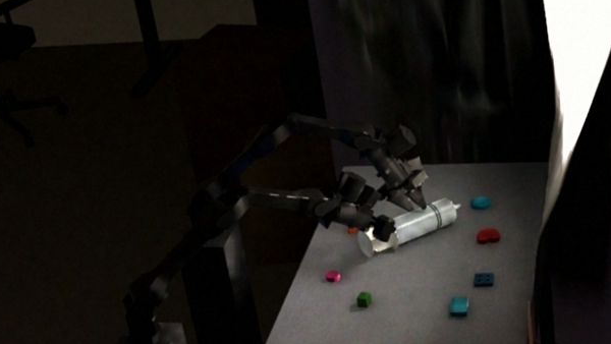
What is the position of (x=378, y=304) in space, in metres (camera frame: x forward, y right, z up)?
(3.077, 0.178, -0.324)

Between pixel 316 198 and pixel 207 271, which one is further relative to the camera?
pixel 207 271

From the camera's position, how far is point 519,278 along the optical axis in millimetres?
3086

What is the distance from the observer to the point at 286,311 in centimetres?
311.1

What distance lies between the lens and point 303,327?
304.0 cm

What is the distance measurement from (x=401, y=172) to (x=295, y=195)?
35.2cm

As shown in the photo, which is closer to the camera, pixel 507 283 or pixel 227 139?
pixel 507 283

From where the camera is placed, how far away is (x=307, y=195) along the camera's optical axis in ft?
10.141

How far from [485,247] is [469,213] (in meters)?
0.188

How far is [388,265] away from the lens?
10.602ft

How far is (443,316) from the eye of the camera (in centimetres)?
299.3

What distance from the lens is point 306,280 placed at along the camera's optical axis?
3.226 meters

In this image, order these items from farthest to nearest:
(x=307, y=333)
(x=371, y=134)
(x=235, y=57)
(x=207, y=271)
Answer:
(x=235, y=57) > (x=207, y=271) > (x=371, y=134) > (x=307, y=333)

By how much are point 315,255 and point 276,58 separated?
1761 mm

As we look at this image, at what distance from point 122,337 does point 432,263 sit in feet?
2.618

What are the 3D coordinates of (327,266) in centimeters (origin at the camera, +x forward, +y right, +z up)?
(327.2, 5.7, -24.4)

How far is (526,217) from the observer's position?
3.338 m
